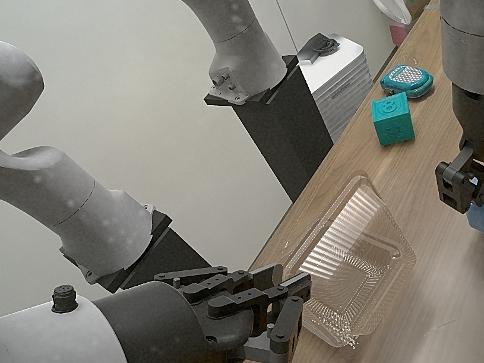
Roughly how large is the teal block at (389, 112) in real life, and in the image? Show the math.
True size: about 7.5 cm
Edges: (386, 96), (397, 141)
Size in the image = sqrt((397 - 386)^2 + (141 - 96)^2) = 46 px
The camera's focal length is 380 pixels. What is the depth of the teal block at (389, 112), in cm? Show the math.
Distance = focal length * true size / size in the image = 380 * 7.5 / 46 = 62.0 cm
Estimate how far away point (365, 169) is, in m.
0.606
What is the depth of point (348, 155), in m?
0.642
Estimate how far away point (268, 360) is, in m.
0.221
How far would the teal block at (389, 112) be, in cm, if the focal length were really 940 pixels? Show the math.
Distance = focal length * true size / size in the image = 940 * 7.5 / 46 = 153.3 cm
